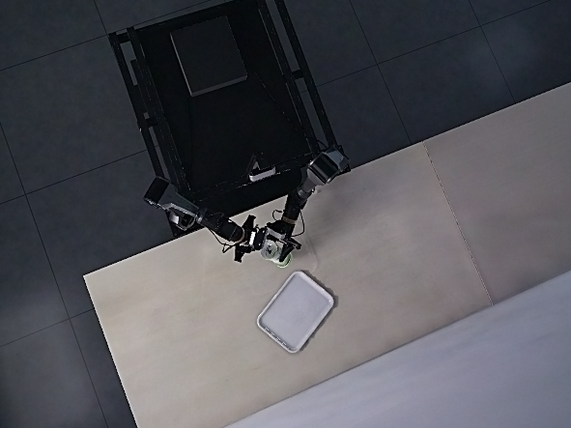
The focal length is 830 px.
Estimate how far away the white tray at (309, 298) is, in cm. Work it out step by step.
Physical size ≈ 25.9 cm
Edge pixels: (274, 339), (317, 284)
Size in pixels = √((317 − 274)² + (339 − 284)²) = 70 px
Depth = focal length × physical size / size in pixels = 830 × 25.9 / 70 = 307.1 cm
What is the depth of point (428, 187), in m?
3.308
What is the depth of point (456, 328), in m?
3.044
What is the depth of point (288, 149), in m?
3.271
